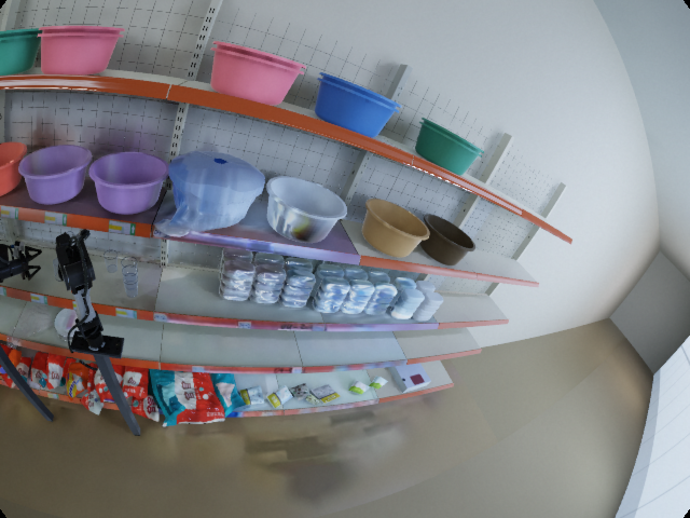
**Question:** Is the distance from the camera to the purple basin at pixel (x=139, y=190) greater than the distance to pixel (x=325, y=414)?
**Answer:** no

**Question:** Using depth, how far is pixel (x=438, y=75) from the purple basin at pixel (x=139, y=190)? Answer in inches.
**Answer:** roughly 49.9 in

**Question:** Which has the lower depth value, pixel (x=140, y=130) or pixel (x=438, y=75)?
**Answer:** pixel (x=140, y=130)

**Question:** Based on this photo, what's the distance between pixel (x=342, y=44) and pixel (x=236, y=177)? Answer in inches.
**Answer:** roughly 25.8 in

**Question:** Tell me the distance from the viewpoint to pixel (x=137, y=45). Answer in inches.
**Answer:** roughly 25.9 in

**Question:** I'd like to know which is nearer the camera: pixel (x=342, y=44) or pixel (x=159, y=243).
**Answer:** pixel (x=342, y=44)

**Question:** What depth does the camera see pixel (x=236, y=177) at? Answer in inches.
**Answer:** roughly 33.4 in

